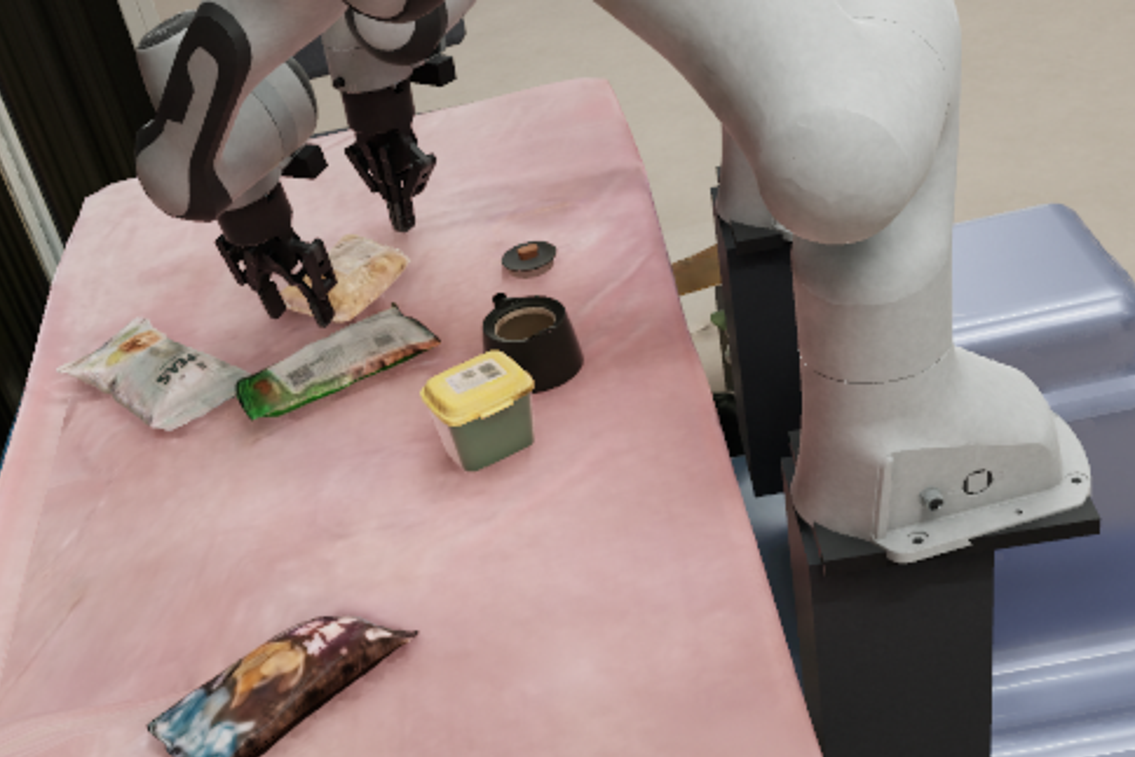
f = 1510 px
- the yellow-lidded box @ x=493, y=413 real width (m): 0.1
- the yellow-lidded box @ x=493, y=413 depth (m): 1.3
